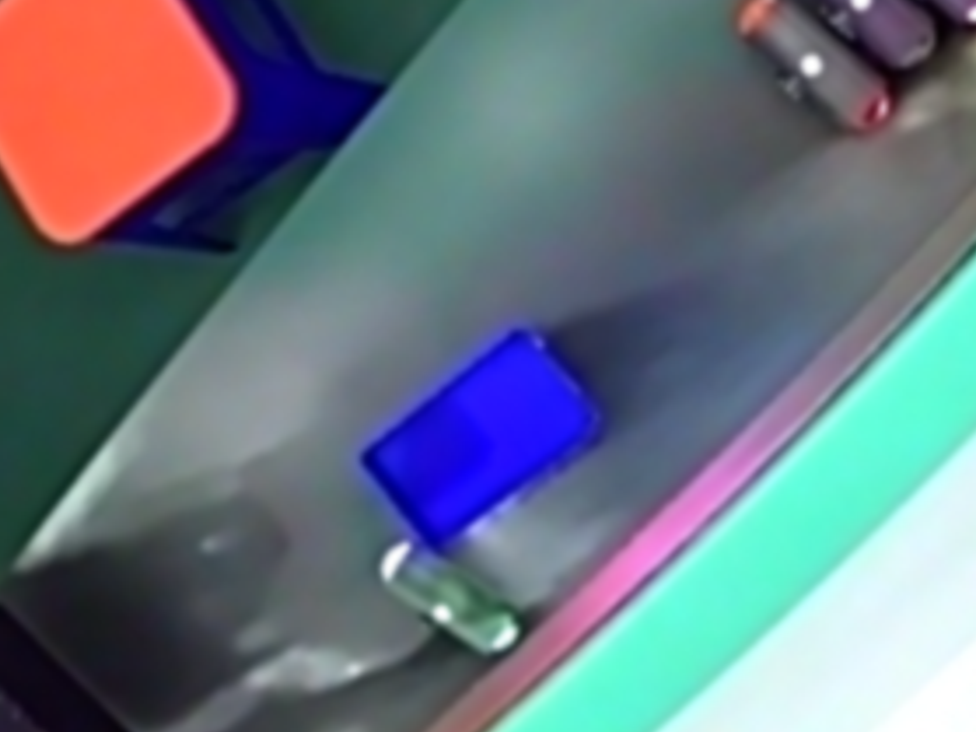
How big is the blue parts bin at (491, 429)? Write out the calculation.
Real size: about 16.6 cm
Opposite edges: (395, 507), (562, 373)
Size in the image = sqrt((562 - 395)^2 + (507 - 373)^2) = 214 px
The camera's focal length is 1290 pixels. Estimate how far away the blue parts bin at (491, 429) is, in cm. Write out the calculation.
Depth = focal length * real size / size in the image = 1290 * 16.6 / 214 = 100.1 cm
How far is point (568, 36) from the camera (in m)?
0.892
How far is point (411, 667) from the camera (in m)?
1.039
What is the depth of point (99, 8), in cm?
130.6
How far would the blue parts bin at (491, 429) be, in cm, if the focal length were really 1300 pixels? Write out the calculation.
Depth = focal length * real size / size in the image = 1300 * 16.6 / 214 = 100.8 cm
